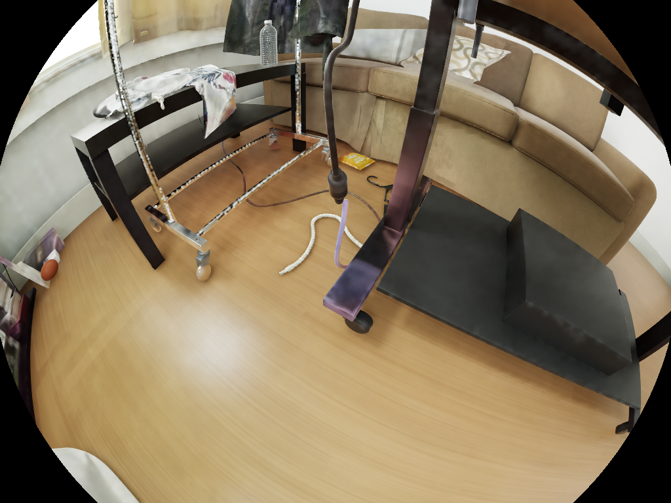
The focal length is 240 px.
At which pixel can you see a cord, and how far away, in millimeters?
(306, 253), 680 millimeters

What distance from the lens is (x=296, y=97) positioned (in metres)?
0.872

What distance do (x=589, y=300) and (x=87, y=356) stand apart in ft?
4.554

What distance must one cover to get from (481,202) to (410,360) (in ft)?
2.556

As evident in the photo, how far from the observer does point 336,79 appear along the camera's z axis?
901 millimetres

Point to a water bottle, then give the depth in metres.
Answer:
(266, 46), 0.641 metres

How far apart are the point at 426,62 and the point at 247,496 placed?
2.921 ft

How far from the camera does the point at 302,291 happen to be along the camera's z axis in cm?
60.6

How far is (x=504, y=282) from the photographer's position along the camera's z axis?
0.488 m

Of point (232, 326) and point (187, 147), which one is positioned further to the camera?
point (187, 147)

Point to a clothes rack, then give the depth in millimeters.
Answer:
(189, 236), 553 millimeters

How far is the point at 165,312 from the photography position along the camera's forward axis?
0.524 m

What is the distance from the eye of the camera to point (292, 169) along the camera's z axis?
100.4cm

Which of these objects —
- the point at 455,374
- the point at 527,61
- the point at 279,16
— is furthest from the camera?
the point at 527,61

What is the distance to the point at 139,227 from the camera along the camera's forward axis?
1.687ft

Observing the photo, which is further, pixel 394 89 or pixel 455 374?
pixel 394 89

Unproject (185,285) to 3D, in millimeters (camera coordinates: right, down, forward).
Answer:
(-433, 97, 588)

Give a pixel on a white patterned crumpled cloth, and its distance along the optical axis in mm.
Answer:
(211,89), 510 mm

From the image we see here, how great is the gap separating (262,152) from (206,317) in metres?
0.898

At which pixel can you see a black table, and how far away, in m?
(132,172), 0.596 m

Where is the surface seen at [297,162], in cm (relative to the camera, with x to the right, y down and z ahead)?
(-17.9, -41.4, 105.1)

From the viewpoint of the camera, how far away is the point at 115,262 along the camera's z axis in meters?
0.612
